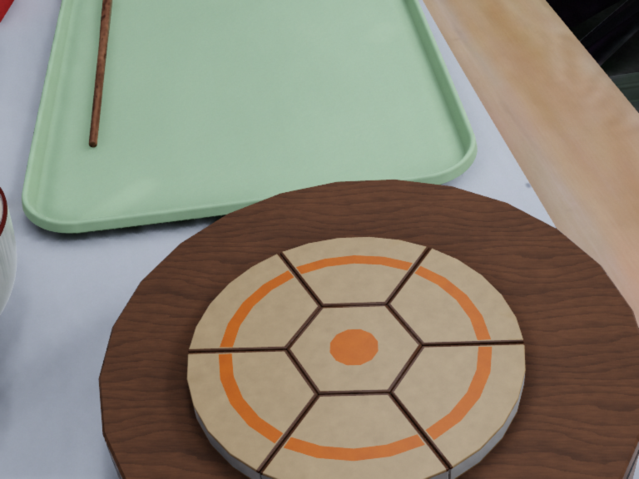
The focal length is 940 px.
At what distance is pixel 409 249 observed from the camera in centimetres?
38.9

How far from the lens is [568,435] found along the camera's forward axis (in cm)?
32.4

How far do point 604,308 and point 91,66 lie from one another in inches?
16.69

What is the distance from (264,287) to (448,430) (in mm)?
100

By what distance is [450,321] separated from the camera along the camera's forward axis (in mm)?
357

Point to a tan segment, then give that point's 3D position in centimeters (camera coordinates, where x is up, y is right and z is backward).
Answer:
[369,268], at (-1.2, 2.1, -38.2)

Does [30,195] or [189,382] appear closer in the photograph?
[189,382]

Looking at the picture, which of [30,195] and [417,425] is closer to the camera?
[417,425]

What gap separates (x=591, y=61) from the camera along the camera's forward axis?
65.8 cm

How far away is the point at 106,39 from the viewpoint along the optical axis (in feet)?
2.224

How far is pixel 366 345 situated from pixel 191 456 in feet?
0.248

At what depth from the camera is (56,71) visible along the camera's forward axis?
0.650 metres

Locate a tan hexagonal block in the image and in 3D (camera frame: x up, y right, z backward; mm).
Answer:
(367, 353), at (-42, 18, -348)

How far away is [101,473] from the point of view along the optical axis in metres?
0.402

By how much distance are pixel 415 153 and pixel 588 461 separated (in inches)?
10.63

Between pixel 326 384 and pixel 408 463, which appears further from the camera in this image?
pixel 326 384

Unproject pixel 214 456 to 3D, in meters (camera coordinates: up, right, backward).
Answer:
(-0.076, -0.037, -0.329)

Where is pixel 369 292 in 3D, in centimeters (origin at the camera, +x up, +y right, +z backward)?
(-2.1, 2.0, -37.2)

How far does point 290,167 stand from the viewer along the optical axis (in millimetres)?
551

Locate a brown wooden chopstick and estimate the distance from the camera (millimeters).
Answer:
(106, 33), 682 millimeters
